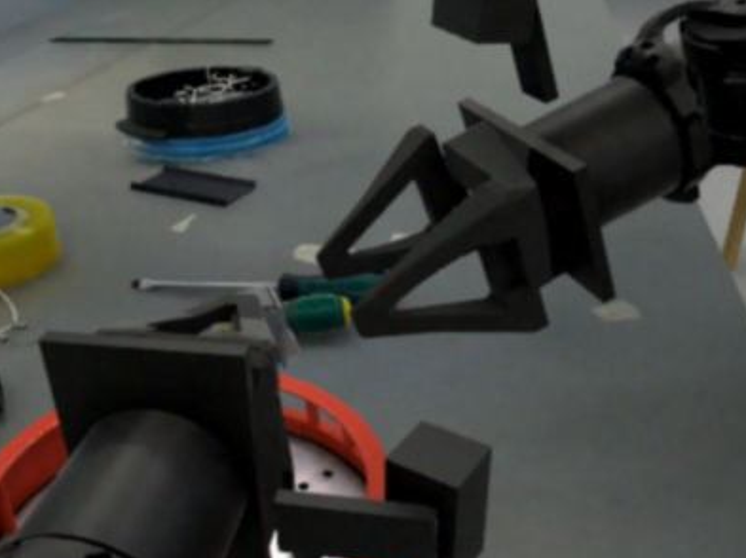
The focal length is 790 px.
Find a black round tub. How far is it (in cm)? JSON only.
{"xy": [251, 105], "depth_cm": 104.5}
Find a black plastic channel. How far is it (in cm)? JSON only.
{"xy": [232, 186], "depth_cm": 95.3}
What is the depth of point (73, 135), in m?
1.16
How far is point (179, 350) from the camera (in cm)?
23.2
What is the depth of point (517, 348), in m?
0.63
